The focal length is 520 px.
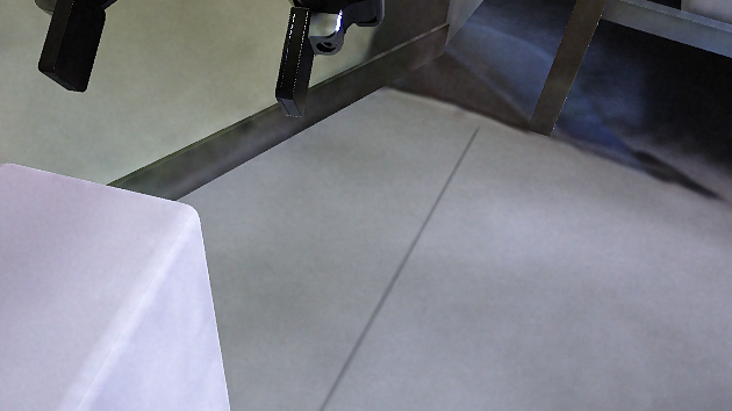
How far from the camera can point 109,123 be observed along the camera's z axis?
0.493 meters

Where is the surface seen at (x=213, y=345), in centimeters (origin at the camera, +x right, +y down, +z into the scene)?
(-6.0, 5.5, 21.2)

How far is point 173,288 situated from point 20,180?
0.060 m

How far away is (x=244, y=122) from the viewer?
0.625 meters

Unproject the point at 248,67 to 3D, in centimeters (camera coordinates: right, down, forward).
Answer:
(-13.4, -15.7, 59.4)

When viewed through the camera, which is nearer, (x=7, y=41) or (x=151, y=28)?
(x=7, y=41)

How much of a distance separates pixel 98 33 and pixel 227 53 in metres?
0.349

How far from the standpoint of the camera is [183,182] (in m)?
0.594

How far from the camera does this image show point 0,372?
0.399 feet

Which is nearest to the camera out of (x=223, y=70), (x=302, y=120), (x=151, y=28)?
(x=151, y=28)

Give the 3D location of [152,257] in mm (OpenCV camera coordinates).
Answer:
(-61, 15, 152)

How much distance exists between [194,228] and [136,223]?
0.017 metres

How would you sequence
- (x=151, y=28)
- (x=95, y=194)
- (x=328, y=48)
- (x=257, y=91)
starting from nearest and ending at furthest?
1. (x=95, y=194)
2. (x=328, y=48)
3. (x=151, y=28)
4. (x=257, y=91)

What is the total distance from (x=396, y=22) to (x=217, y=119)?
0.338 meters

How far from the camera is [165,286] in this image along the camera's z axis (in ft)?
0.504

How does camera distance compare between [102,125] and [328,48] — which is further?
[102,125]

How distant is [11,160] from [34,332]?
15.01 inches

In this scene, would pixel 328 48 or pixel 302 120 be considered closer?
pixel 328 48

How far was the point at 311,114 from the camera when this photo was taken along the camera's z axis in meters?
0.720

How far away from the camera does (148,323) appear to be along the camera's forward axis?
0.146 metres

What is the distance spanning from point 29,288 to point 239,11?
0.466 m

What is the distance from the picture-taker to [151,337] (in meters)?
0.150

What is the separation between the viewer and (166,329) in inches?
6.31
